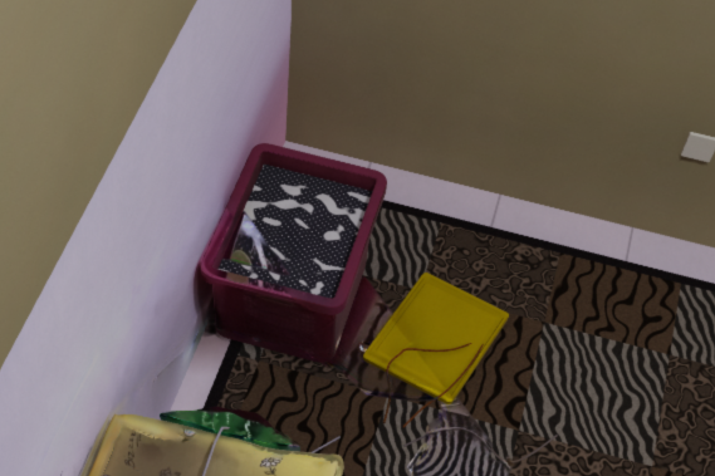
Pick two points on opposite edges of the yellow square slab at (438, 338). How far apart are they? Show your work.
True size ≈ 29.4 cm
Edges: (395, 310), (477, 364)
Apparent size = sqrt((477 - 395)^2 + (364 - 310)^2) = 98 px
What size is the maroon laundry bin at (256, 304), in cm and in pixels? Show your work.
True size ≈ 57.1 cm
Edges: (260, 347), (313, 154)
Apparent size = sqrt((313 - 260)^2 + (347 - 154)^2) = 200 px
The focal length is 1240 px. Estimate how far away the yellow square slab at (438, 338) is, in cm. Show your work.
Distance = focal length * true size / apparent size = 1240 * 29.4 / 98 = 372.0 cm
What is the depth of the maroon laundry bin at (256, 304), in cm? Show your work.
Distance = focal length * true size / apparent size = 1240 * 57.1 / 200 = 354.0 cm
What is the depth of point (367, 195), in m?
3.523
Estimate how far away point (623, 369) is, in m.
3.596
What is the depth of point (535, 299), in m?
3.718
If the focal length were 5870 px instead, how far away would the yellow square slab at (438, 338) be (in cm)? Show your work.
Distance = focal length * true size / apparent size = 5870 * 29.4 / 98 = 1761.0 cm
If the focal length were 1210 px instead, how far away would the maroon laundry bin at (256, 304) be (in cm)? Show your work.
Distance = focal length * true size / apparent size = 1210 * 57.1 / 200 = 345.5 cm
